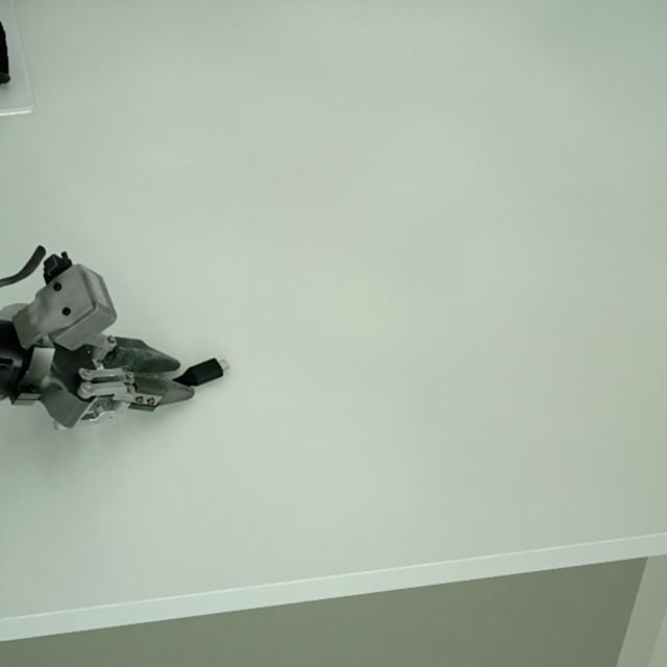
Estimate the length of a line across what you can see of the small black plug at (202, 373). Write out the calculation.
Physical span ≈ 3.6 cm
Opposite edges: (182, 381), (228, 363)
Span in pixels = sqrt((228 - 182)^2 + (381 - 363)^2) = 49 px
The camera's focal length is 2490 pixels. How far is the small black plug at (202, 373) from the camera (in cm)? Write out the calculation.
Depth = focal length * physical span / span in pixels = 2490 * 3.6 / 49 = 182.9 cm
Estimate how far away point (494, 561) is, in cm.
166.2
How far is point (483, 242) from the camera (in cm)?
183.5
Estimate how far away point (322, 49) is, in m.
1.953
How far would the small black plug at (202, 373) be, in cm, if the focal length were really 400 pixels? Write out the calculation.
Depth = focal length * physical span / span in pixels = 400 * 3.6 / 49 = 29.4 cm
